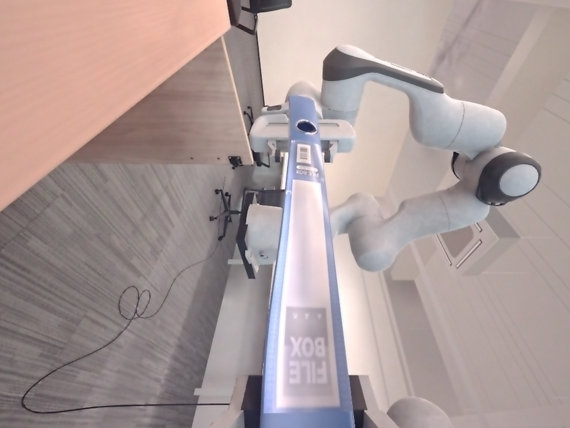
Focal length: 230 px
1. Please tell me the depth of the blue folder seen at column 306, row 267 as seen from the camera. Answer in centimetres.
13 cm
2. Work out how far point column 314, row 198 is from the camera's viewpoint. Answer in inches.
7 in
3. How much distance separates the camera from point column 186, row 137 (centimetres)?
76 cm
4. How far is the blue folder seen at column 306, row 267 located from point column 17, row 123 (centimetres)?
18 cm
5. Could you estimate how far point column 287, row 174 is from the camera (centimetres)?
18 cm
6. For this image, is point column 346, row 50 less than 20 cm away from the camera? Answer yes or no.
no
